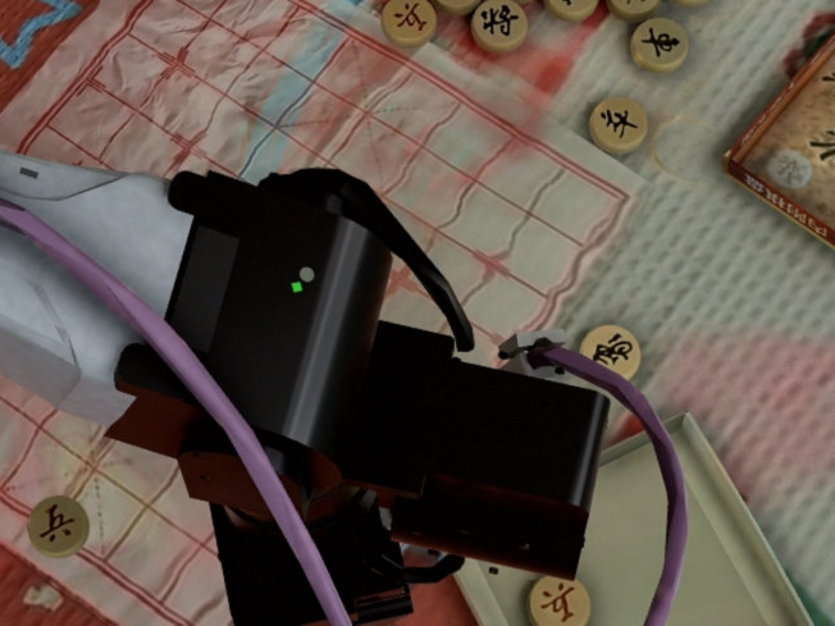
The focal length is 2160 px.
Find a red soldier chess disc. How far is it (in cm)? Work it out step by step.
Location: (56, 513)
Edges: (36, 550), (80, 505)
Size in pixels = sqrt((80 - 36)**2 + (550 - 505)**2) = 63 px
True size ~ 2.6 cm
Distance = focal length * true size / size in pixels = 2160 * 2.6 / 63 = 89.1 cm
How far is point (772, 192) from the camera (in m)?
0.969
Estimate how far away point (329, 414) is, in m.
0.589
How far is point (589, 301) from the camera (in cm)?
96.8
